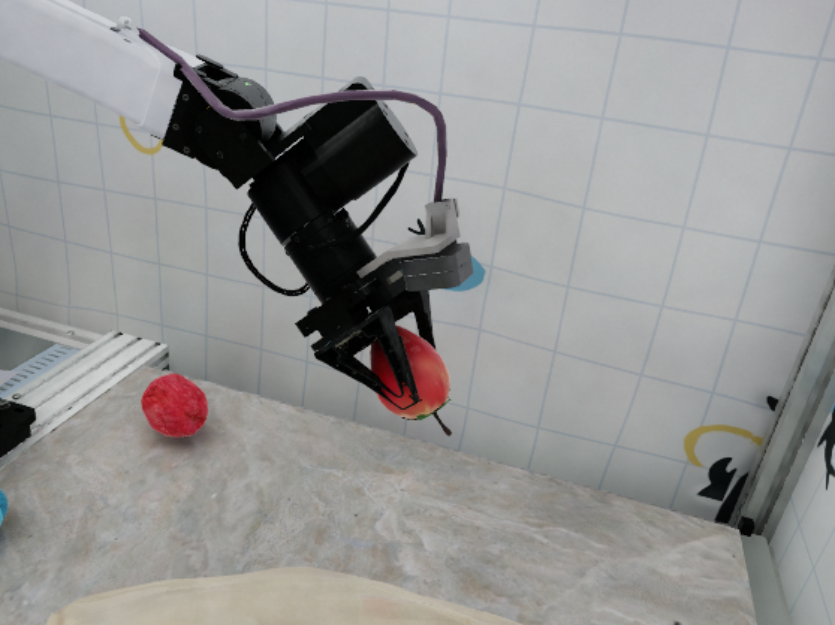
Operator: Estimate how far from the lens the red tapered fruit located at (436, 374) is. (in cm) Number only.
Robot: 53.2
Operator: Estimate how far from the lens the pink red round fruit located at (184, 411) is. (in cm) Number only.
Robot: 72.3
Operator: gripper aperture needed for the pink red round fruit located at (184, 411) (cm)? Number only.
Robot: 7.1
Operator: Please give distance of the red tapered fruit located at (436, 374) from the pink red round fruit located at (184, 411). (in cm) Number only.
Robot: 31.5
